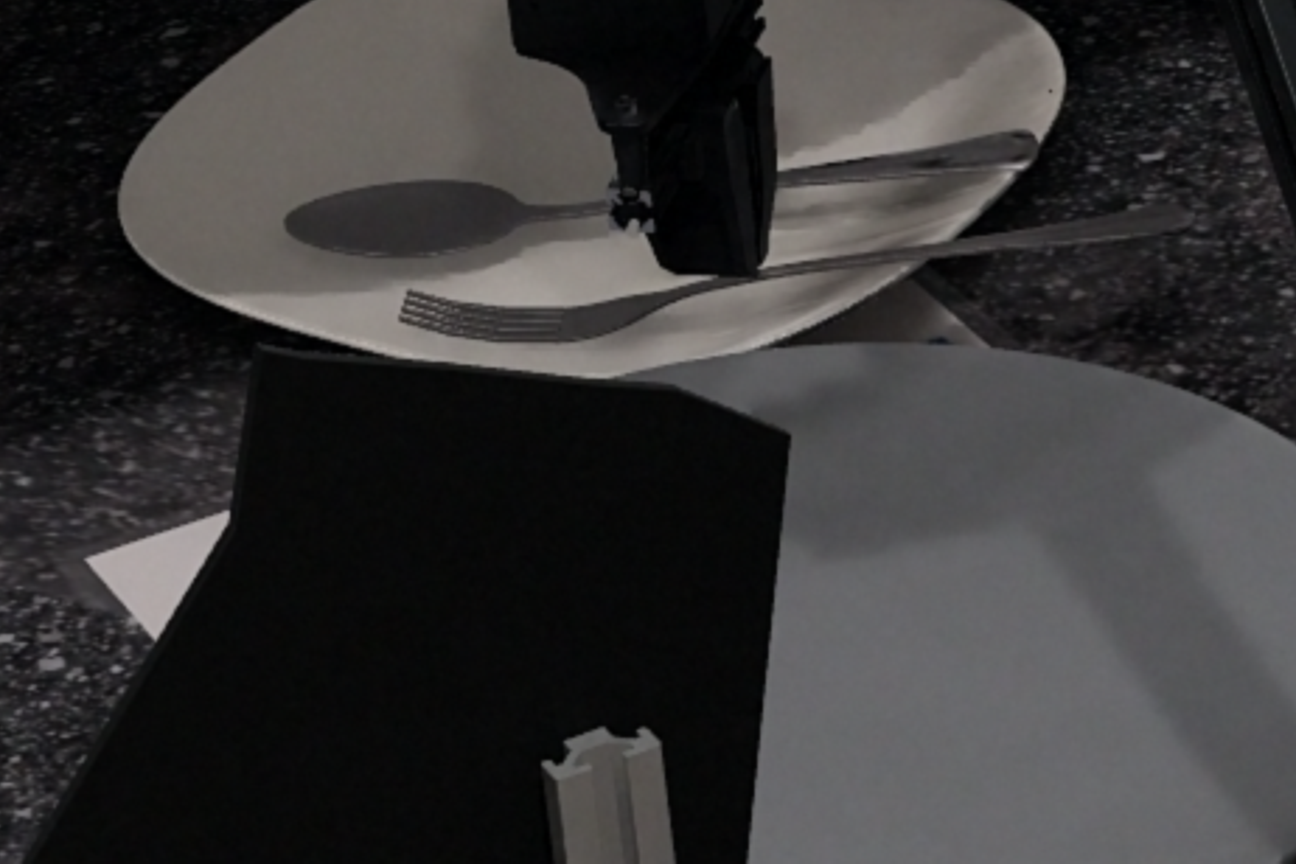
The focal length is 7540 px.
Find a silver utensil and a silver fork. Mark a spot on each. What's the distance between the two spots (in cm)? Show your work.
Silver utensil: at (424, 225), depth ≈ 183.2 cm
Silver fork: at (573, 329), depth ≈ 177.6 cm
Gap in the image plane ≈ 4.5 cm
Depth gap = 183.2 − 177.6 = 5.6 cm
Total distance = √(gap in the image plane² + depth gap²) = √(4.5² + 5.6²) = 7.2 cm
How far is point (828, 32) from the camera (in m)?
1.894
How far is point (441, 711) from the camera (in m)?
1.274
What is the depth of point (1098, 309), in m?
1.785
